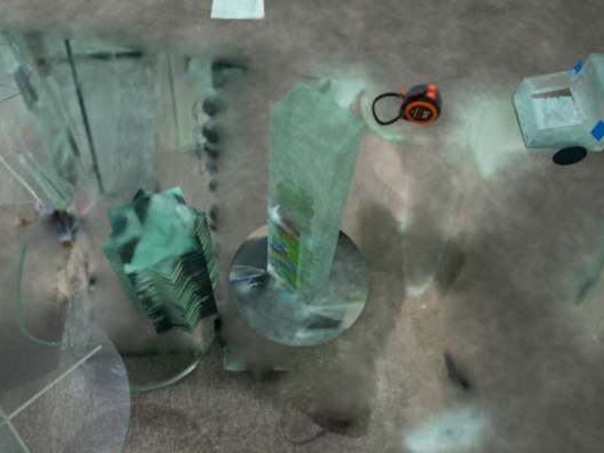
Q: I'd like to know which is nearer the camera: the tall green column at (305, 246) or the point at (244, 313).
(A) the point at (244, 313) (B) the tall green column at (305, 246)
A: (B) the tall green column at (305, 246)
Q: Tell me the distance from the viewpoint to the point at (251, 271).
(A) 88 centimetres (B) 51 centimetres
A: (A) 88 centimetres
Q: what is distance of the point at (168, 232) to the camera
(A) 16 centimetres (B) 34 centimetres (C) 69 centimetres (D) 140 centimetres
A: (C) 69 centimetres
